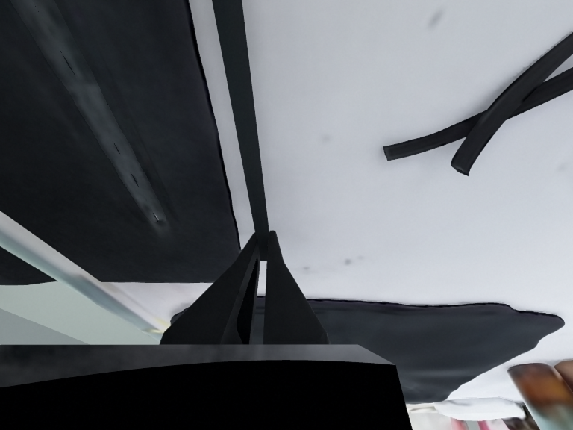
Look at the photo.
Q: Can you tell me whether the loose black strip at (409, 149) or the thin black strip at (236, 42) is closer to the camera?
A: The thin black strip
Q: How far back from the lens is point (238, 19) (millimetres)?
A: 62 millimeters
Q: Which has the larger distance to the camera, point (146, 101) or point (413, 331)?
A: Point (413, 331)
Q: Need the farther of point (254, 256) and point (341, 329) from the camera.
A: Point (341, 329)
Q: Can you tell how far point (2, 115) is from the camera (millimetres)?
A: 109 millimeters
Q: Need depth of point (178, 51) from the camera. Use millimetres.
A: 90 millimeters
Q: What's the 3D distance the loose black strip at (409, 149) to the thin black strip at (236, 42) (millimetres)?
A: 94 millimeters
